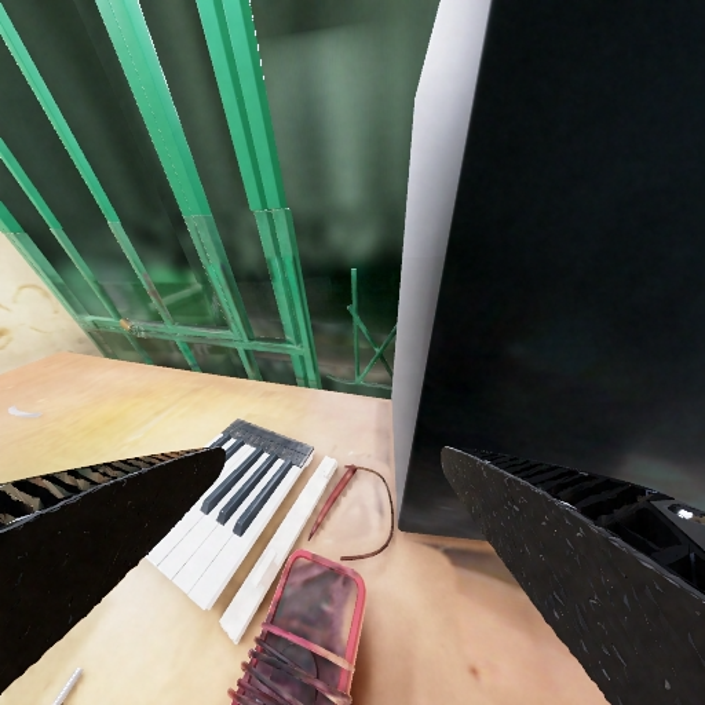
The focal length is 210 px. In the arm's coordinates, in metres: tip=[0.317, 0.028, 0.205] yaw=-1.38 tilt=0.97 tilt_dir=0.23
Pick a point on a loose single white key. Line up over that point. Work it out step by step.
Loose single white key: pixel (300, 510)
Going straight down, the gripper lands at: (356, 567)
Gap right in the picture ≈ -0.069 m
Gap up in the picture ≈ 0.049 m
Picture right, in the arm's axes = (cos(yaw), sin(yaw)) = (cos(-1.38), sin(-1.38)) = (0.190, -0.982)
Picture up, in the arm's axes = (-sin(yaw), cos(yaw)) = (0.982, 0.190)
Move = gap right * picture right + gap up * picture up = -0.069 * (0.190, -0.982) + 0.049 * (0.982, 0.190) = (0.035, 0.077) m
Target = tip + move = (0.317, 0.028) + (0.035, 0.077) = (0.352, 0.105) m
Distance to move = sqrt(0.035^2 + 0.077^2) = 0.085 m
Lined up before moving (within 0.02 m)? 0.085 >= 0.02, so no
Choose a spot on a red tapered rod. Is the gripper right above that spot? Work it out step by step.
Red tapered rod: pixel (339, 486)
Going straight down, the gripper lands at: (356, 567)
Gap right in the picture ≈ -0.021 m
Gap up in the picture ≈ 0.075 m
Picture right, in the arm's axes = (cos(yaw), sin(yaw)) = (cos(-1.38), sin(-1.38)) = (0.190, -0.982)
Picture up, in the arm's axes = (-sin(yaw), cos(yaw)) = (0.982, 0.190)
Move = gap right * picture right + gap up * picture up = -0.021 * (0.190, -0.982) + 0.075 * (0.982, 0.190) = (0.070, 0.035) m
Target = tip + move = (0.317, 0.028) + (0.070, 0.035) = (0.387, 0.063) m
Distance to move = sqrt(0.070^2 + 0.035^2) = 0.078 m
Lined up (within 0.02 m)? 0.078 >= 0.02, so no
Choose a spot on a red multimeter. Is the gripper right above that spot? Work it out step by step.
Red multimeter: pixel (324, 602)
Going straight down, the gripper lands at: (356, 567)
Gap right in the picture ≈ -0.025 m
Gap up in the picture ≈ -0.031 m
Picture right, in the arm's axes = (cos(yaw), sin(yaw)) = (cos(-1.38), sin(-1.38)) = (0.190, -0.982)
Picture up, in the arm's axes = (-sin(yaw), cos(yaw)) = (0.982, 0.190)
Move = gap right * picture right + gap up * picture up = -0.025 * (0.190, -0.982) + (-0.031) * (0.982, 0.190) = (-0.035, 0.019) m
Target = tip + move = (0.317, 0.028) + (-0.035, 0.019) = (0.282, 0.047) m
Distance to move = sqrt((-0.035)^2 + 0.019^2) = 0.040 m
Lined up (within 0.02 m)? 0.040 >= 0.02, so no
